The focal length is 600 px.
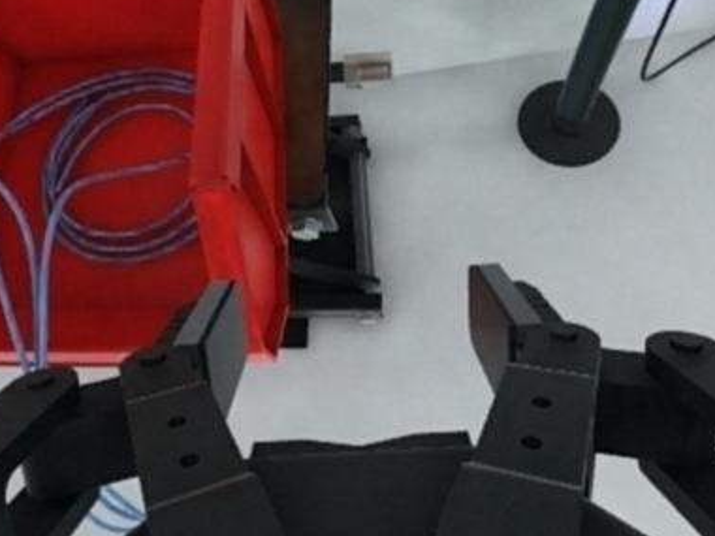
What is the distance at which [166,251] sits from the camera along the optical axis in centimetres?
34.9

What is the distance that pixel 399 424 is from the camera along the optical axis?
0.607 metres

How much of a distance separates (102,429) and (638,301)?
604 mm

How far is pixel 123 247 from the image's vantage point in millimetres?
352

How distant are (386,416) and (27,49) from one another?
1.463 ft

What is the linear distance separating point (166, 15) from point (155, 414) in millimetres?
342

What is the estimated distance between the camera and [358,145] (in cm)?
65.5

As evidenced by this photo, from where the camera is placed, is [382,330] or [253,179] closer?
[253,179]

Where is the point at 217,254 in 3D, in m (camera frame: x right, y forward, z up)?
(-0.054, 0.230, 0.005)

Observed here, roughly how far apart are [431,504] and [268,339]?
9.44 inches

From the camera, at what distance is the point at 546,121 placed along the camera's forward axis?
0.675 meters

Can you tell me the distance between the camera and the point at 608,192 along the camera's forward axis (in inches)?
25.66

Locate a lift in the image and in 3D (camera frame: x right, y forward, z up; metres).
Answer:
(322, 158), at (-0.021, 0.357, 0.066)

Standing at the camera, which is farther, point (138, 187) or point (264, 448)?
point (138, 187)

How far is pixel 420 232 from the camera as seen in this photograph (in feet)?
2.170

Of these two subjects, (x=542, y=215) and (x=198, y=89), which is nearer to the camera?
(x=198, y=89)

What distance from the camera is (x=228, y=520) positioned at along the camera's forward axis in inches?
2.47

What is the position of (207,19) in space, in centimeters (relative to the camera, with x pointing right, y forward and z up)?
(-6.0, 23.3, 10.0)
